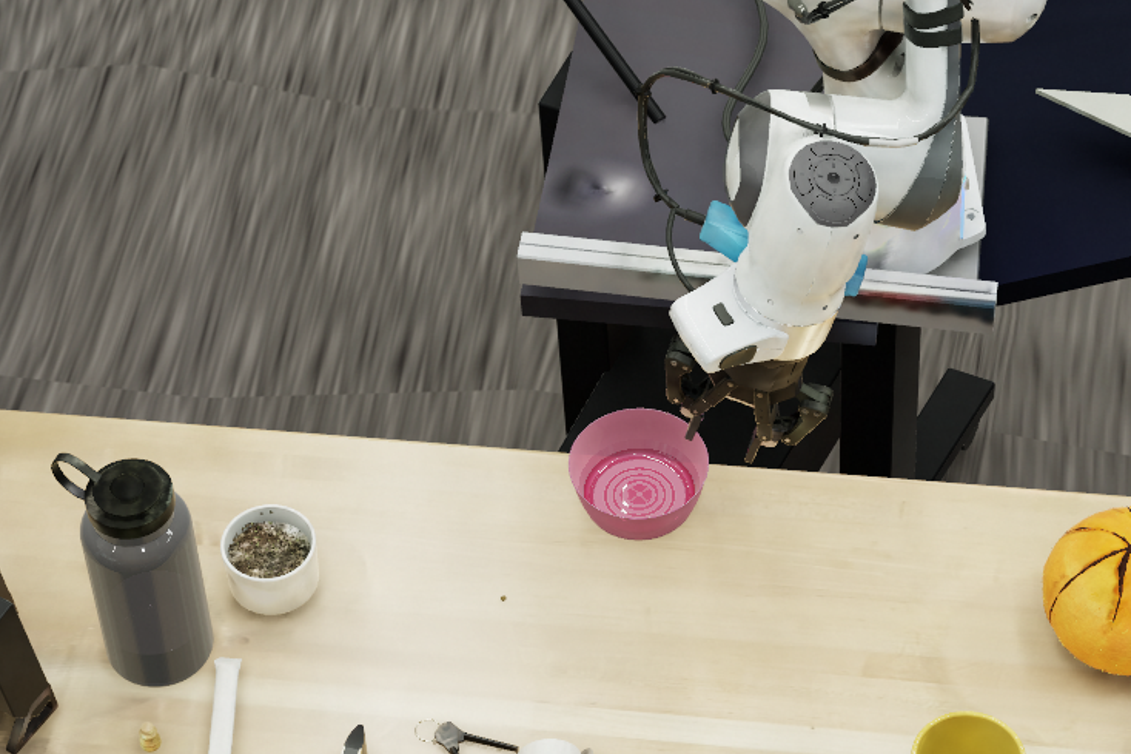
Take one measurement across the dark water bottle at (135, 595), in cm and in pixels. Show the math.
Physical size ≈ 8.9 cm
Edges: (95, 604), (203, 582)
Size in the image = sqrt((203 - 95)^2 + (604 - 582)^2) = 110 px
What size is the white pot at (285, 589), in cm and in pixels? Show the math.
Physical size ≈ 9.2 cm
Edges: (258, 505), (285, 611)
Size in the image = sqrt((285 - 258)^2 + (611 - 505)^2) = 109 px
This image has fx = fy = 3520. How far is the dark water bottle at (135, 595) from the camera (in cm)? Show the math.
Depth = focal length * physical size / size in the image = 3520 * 8.9 / 110 = 284.8 cm
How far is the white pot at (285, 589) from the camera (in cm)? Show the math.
Depth = focal length * physical size / size in the image = 3520 * 9.2 / 109 = 297.1 cm
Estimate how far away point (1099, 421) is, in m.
4.213
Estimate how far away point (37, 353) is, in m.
4.451
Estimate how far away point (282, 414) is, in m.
4.350
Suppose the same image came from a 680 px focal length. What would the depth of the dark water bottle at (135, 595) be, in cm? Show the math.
Depth = focal length * physical size / size in the image = 680 * 8.9 / 110 = 55.0 cm
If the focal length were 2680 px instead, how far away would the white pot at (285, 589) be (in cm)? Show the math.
Depth = focal length * physical size / size in the image = 2680 * 9.2 / 109 = 226.2 cm
